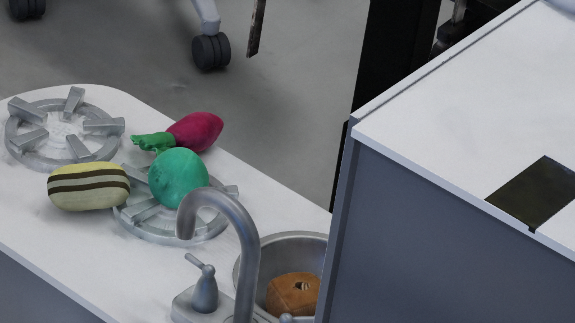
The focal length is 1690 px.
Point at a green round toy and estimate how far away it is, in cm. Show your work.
Location: (184, 166)
Edges: (152, 193), (200, 158)
Span in the image = sqrt((200 - 152)^2 + (193 - 158)^2) = 59 px
Real span ≈ 6.4 cm
Distance = focal length * real span / span in the image = 1690 * 6.4 / 59 = 183.3 cm
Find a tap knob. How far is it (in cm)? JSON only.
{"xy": [205, 285], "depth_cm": 170.2}
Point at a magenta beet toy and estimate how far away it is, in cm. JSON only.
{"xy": [193, 138], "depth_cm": 191.3}
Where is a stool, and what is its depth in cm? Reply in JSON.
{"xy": [210, 53], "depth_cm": 285.1}
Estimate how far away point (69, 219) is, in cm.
183.4
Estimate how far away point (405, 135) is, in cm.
137.7
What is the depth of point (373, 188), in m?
1.42
